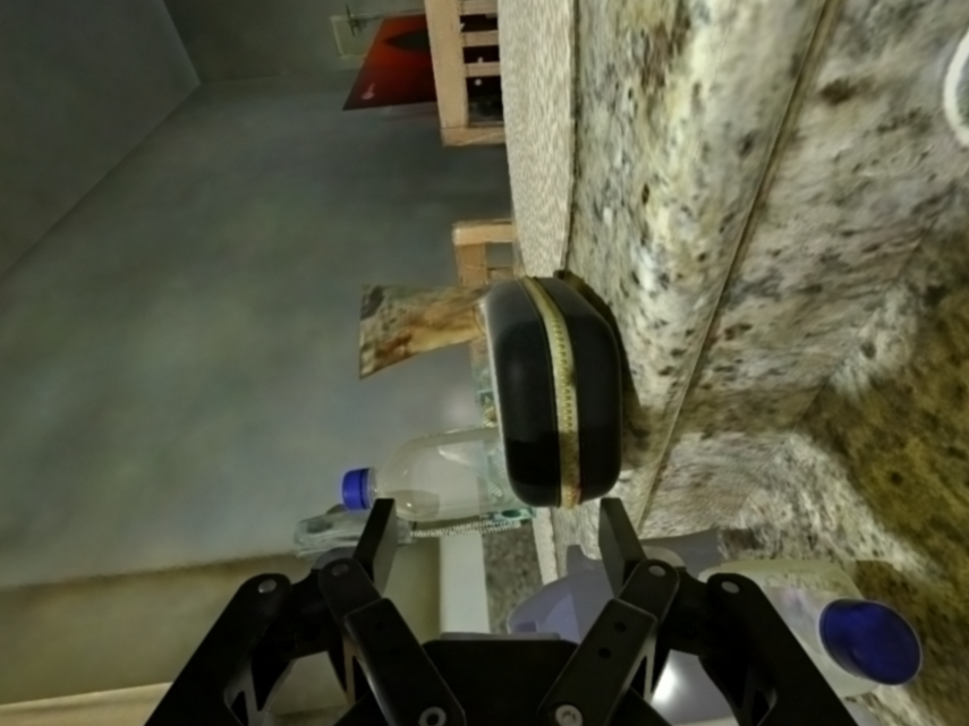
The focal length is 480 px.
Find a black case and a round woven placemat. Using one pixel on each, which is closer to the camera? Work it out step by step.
Black case: pixel (528, 334), depth: about 21.2 cm
Round woven placemat: pixel (553, 70), depth: about 27.3 cm
Depths: 21.2 < 27.3
Closer: black case
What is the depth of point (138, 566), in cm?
100.8
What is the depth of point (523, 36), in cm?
36.8
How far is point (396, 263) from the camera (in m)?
1.73
